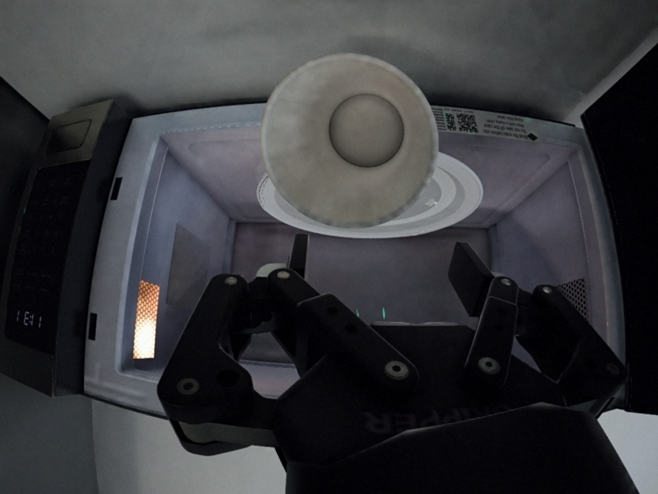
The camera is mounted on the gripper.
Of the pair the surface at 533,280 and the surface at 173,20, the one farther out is the surface at 533,280.
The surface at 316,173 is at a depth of 21 centimetres.
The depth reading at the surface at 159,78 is 27 centimetres.
